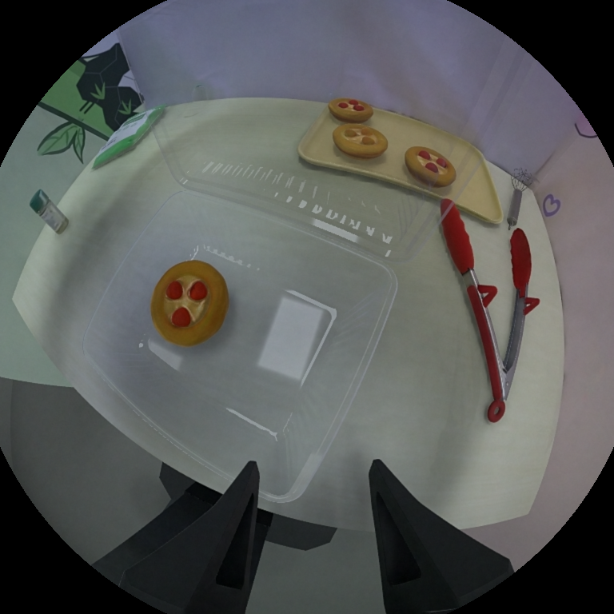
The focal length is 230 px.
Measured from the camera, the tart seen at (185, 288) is 174 mm away.
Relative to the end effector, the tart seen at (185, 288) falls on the left.
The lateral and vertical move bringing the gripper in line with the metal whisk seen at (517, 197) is 335 mm right and 191 mm up.
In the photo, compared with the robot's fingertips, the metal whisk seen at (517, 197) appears higher.
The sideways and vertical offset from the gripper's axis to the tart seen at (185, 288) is 104 mm left and 58 mm up.
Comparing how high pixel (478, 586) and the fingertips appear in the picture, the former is lower.
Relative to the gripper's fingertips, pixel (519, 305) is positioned 241 mm right, 40 mm up and 120 mm forward.
